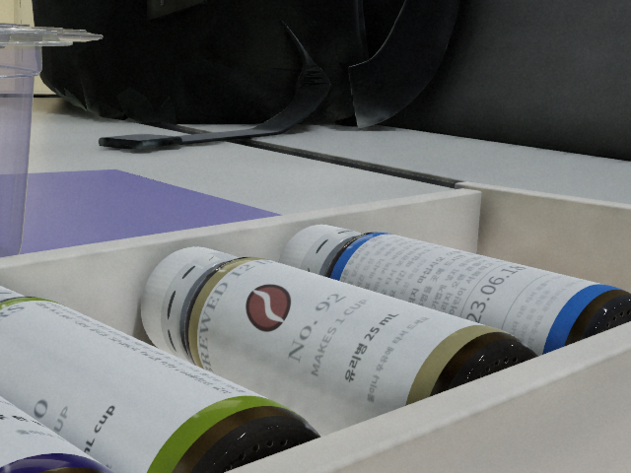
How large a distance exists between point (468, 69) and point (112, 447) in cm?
64.2

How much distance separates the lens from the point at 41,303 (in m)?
0.15

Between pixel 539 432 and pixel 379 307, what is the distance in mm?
33

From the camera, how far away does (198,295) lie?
7.00 inches

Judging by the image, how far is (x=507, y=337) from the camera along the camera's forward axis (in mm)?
141

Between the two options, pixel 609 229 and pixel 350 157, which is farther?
pixel 350 157

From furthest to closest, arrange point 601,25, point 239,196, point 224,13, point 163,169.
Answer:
point 224,13, point 601,25, point 163,169, point 239,196

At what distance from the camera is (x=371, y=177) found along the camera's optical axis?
50.4 cm

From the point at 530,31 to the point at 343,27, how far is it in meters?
0.14

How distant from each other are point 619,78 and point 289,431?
551mm

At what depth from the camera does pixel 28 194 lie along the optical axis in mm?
404

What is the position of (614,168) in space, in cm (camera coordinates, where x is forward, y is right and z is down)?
(56.9, 16.2, -3.7)

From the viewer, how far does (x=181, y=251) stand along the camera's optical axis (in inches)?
7.64

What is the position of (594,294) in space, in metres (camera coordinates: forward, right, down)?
(0.165, 0.044, 0.009)

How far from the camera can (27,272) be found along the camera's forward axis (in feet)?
0.58

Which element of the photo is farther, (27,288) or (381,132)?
(381,132)

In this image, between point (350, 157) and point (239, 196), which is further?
point (350, 157)

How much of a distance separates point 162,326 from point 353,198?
25.6 cm

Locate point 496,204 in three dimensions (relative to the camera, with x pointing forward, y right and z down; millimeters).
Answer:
(265, 46, -8)

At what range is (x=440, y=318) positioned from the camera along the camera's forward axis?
14.7cm

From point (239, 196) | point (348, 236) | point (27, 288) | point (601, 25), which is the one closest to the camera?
point (27, 288)

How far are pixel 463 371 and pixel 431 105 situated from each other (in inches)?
25.21

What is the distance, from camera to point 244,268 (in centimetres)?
17.7
